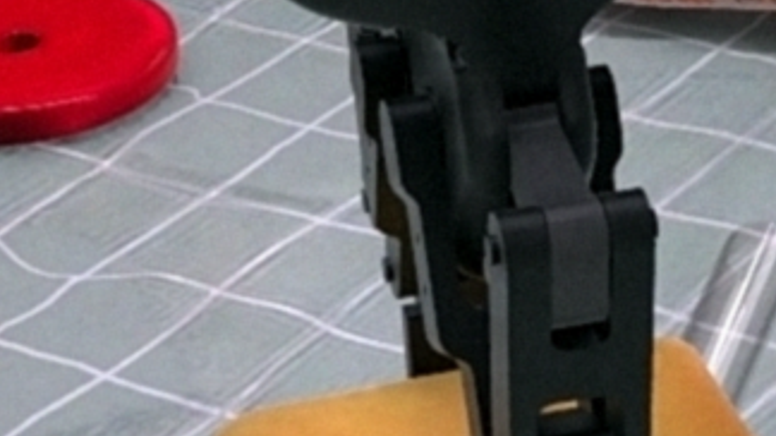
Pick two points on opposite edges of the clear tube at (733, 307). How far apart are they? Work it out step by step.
Physical span ~ 1.9 cm
Endpoints: (701, 293), (775, 325)
Span in the image = sqrt((775 - 701)**2 + (325 - 293)**2) = 81 px
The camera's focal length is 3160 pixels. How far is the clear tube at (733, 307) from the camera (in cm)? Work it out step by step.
Depth = focal length * physical span / span in the image = 3160 * 1.9 / 81 = 74.1 cm
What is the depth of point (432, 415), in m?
0.601
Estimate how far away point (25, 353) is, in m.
0.821
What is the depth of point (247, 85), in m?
0.945
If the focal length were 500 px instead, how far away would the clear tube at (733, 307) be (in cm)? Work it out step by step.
Depth = focal length * physical span / span in the image = 500 * 1.9 / 81 = 11.7 cm
